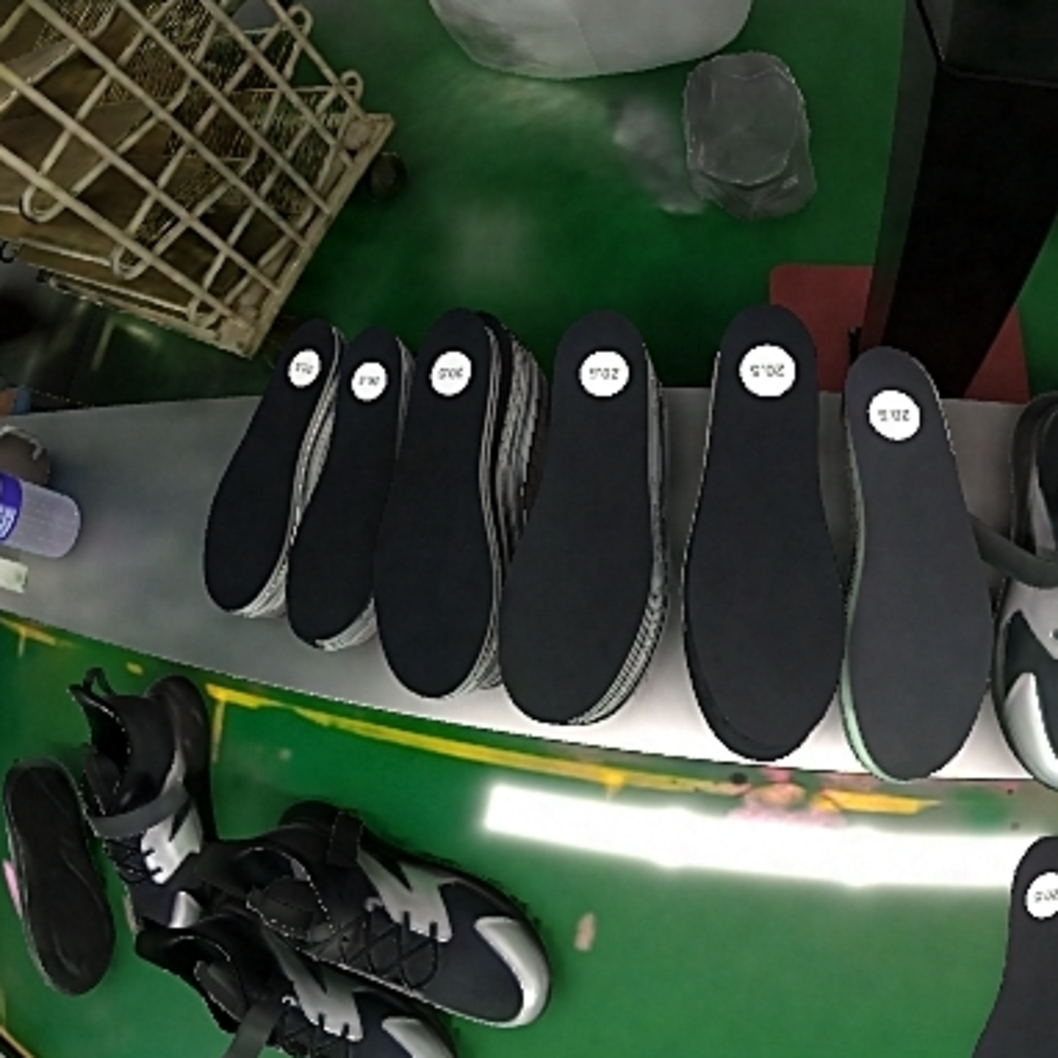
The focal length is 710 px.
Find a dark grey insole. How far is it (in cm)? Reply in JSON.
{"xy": [779, 627], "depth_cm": 31.9}
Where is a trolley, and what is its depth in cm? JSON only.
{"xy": [184, 214], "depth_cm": 108.0}
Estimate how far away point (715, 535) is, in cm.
33.9
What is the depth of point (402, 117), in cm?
166.9
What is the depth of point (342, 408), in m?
0.480
